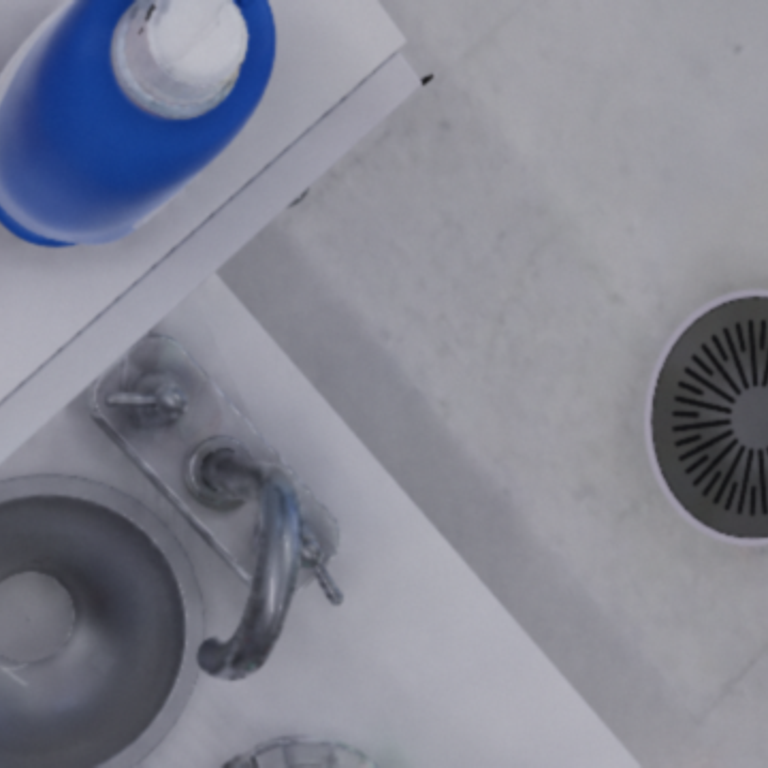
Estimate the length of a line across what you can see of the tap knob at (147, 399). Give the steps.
Actual size ≈ 2.8 cm
Edges: (134, 378), (163, 426)
Size in the image = √((163 - 134)² + (426 - 378)²) = 56 px
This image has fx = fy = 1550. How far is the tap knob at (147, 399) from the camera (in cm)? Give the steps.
Depth = focal length · actual size / size in the image = 1550 · 2.8 / 56 = 77.5 cm
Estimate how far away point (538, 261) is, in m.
1.353
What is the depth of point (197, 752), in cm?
81.3
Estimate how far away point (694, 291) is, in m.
1.410
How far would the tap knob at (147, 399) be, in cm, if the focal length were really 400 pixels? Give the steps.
Depth = focal length · actual size / size in the image = 400 · 2.8 / 56 = 20.0 cm
